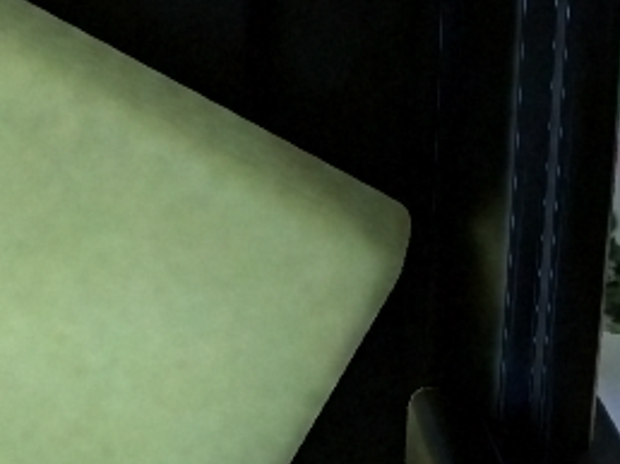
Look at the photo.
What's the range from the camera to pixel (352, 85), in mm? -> ~188 millimeters.
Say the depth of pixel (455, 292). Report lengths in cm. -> ~18.5 centimeters.
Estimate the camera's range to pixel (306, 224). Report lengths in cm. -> ~16.9 centimeters.
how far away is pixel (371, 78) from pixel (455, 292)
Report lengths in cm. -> ~3.0 centimeters.
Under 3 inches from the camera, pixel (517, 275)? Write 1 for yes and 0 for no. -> 0
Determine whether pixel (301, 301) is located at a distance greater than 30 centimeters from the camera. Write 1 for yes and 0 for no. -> 0
